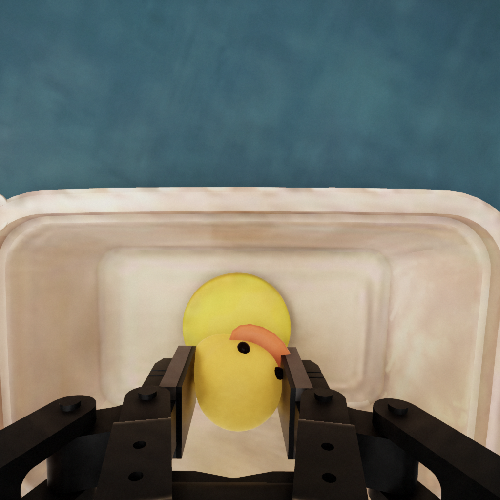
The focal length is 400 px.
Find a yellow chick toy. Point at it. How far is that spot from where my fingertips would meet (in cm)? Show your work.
Where the fingertips would meet: pixel (236, 378), depth ≈ 14.5 cm
Yellow chick toy: pixel (244, 371), depth ≈ 12.5 cm
Forward = object depth − fingertip depth = 12.5 − 14.5 = -2.0 cm
Right of the fingertips ≈ 0.3 cm
Down from the fingertips ≈ -0.9 cm
Total distance = √(forward² + right² + down²) = √((-2.0)² + 0.3² + (-0.9)²) = 2.2 cm
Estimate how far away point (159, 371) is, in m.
0.13
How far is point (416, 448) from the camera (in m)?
0.09
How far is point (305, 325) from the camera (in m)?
0.18
